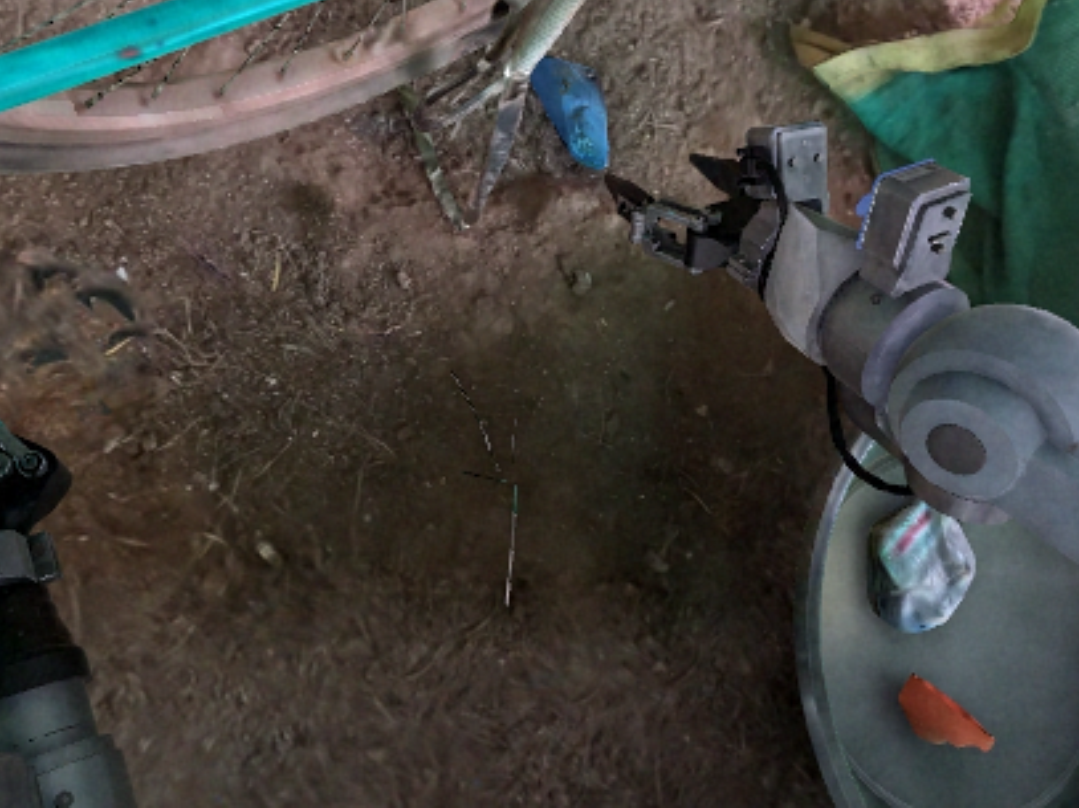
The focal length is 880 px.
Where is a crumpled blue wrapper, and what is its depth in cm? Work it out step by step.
Pixel: (581, 99)
Edge pixels: (555, 58), (606, 161)
Apparent size = √((606 − 555)² + (161 − 58)²) = 115 px
Real size ≈ 9.1 cm
Distance = focal length × real size ÷ apparent size = 880 × 9.1 ÷ 115 = 69.6 cm
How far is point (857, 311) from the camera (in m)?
0.46
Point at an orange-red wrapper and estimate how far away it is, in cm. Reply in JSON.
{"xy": [931, 721], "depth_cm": 65.1}
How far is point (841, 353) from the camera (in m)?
0.47
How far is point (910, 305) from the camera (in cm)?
44.7
